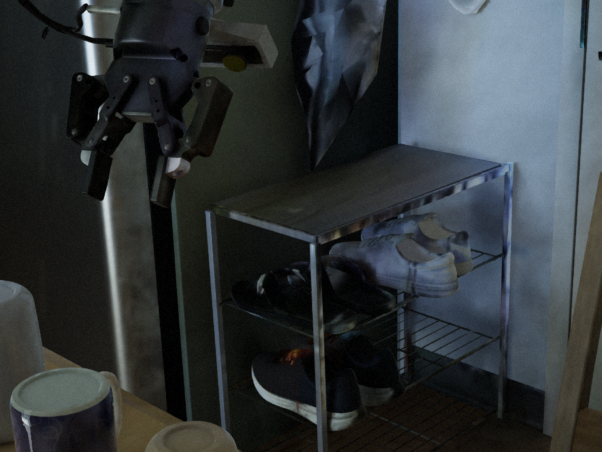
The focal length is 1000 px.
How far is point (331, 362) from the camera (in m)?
2.012
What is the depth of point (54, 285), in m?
2.134
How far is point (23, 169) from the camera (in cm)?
210.3
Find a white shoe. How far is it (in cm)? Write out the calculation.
Pixel: (435, 269)
Endpoints: (389, 287), (404, 233)
Apparent span = √((404 − 389)² + (287 − 233)²) = 56 px
Physical span ≈ 11.6 cm
Depth = focal length × physical span / apparent span = 1000 × 11.6 / 56 = 207.1 cm
